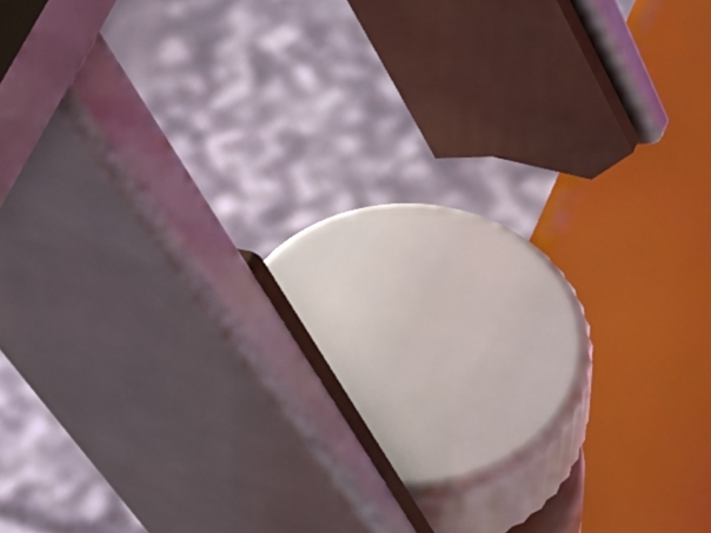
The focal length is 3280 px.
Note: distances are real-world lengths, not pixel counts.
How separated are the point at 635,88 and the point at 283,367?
72 millimetres

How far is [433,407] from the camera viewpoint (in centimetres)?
32.0

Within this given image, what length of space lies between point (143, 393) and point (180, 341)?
0.011 meters

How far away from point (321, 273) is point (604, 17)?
3.9 cm

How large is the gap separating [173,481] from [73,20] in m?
0.064

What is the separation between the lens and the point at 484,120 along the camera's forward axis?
0.347 metres

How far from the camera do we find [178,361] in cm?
28.3

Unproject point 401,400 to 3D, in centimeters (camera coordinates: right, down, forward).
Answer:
(0.5, 1.3, 32.0)

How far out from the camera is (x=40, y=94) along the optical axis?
0.807 ft

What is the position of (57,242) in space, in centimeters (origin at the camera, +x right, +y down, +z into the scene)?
(-2.5, -0.2, 27.4)

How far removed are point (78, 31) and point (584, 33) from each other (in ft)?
0.310

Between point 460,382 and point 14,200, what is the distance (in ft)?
0.216

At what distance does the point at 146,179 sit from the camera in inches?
10.48

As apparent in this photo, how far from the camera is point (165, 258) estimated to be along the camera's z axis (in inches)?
10.64

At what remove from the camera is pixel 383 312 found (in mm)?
327

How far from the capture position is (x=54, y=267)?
277mm

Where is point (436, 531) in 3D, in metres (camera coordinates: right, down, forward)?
(0.008, 0.026, 0.319)

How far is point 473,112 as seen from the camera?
1.137 feet
